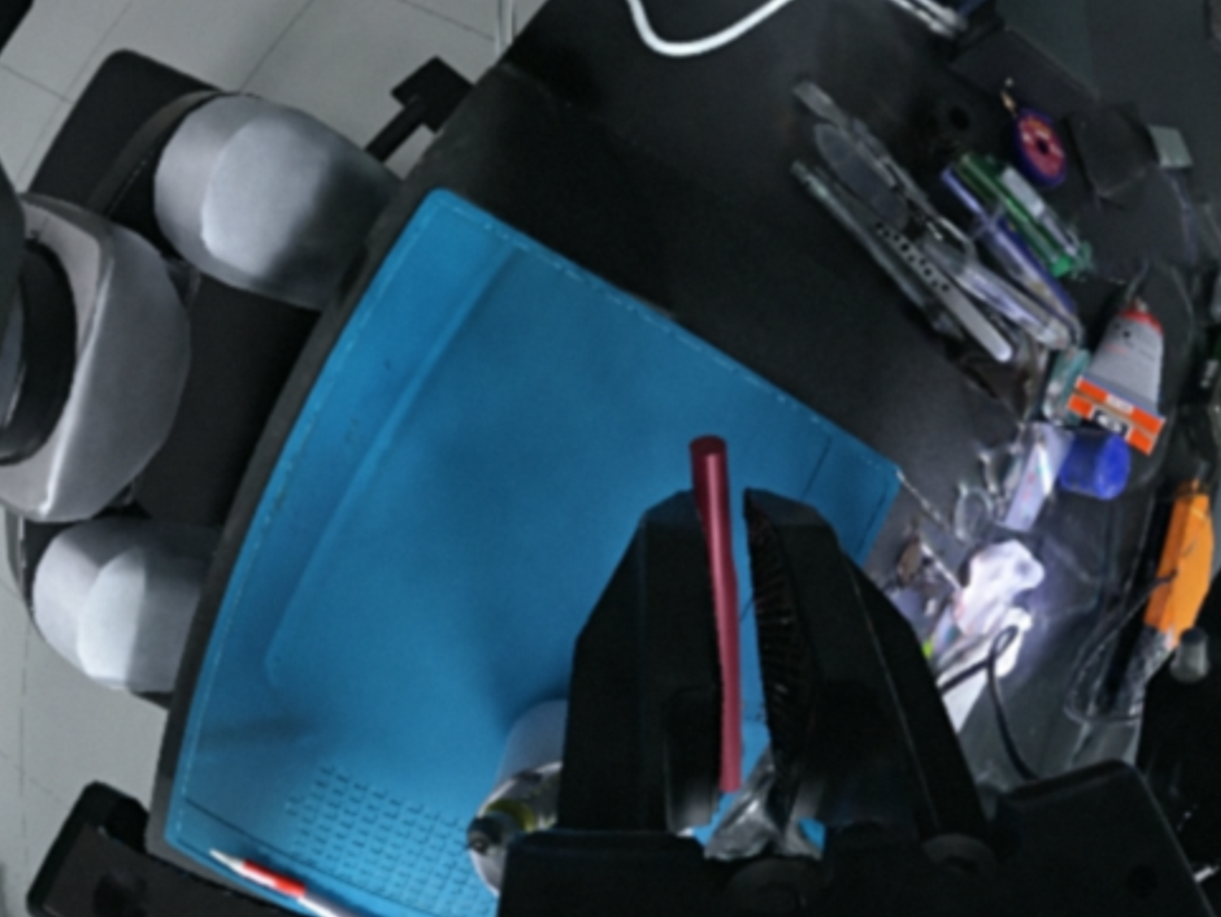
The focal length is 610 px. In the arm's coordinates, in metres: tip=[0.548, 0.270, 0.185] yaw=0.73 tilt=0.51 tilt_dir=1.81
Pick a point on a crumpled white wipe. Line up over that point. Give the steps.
Crumpled white wipe: at (989, 581)
Spot straight below the gripper: (601, 456)
Offset right in the image ≈ 0.205 m
Offset up in the image ≈ -0.076 m
Image right, in the arm's axes = (cos(yaw), sin(yaw)) = (cos(0.73), sin(0.73)) = (0.745, 0.667)
Image up, in the arm's axes = (-sin(yaw), cos(yaw)) = (-0.667, 0.745)
Move = offset right × image right + offset up × image up = 0.205 × (0.745, 0.667) + (-0.076) × (-0.667, 0.745) = (0.203, 0.080) m
Goal = tip + move = (0.548, 0.270) + (0.203, 0.080) = (0.751, 0.350) m
Distance to move = √(0.203² + 0.080²) = 0.218 m
Lined up to begin with (within 0.02 m)? 0.218 ≥ 0.02, so no
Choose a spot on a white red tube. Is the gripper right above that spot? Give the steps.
White red tube: at (1113, 396)
Spot straight below the gripper: (601, 456)
Offset right in the image ≈ 0.278 m
Offset up in the image ≈ 0.023 m
Image right, in the arm's axes = (cos(yaw), sin(yaw)) = (cos(0.73), sin(0.73)) = (0.745, 0.667)
Image up, in the arm's axes = (-sin(yaw), cos(yaw)) = (-0.667, 0.745)
Move = offset right × image right + offset up × image up = 0.278 × (0.745, 0.667) + 0.023 × (-0.667, 0.745) = (0.192, 0.203) m
Goal = tip + move = (0.548, 0.270) + (0.192, 0.203) = (0.740, 0.473) m
Distance to move = √(0.192² + 0.203²) = 0.279 m
Lined up (within 0.02 m)? 0.279 ≥ 0.02, so no
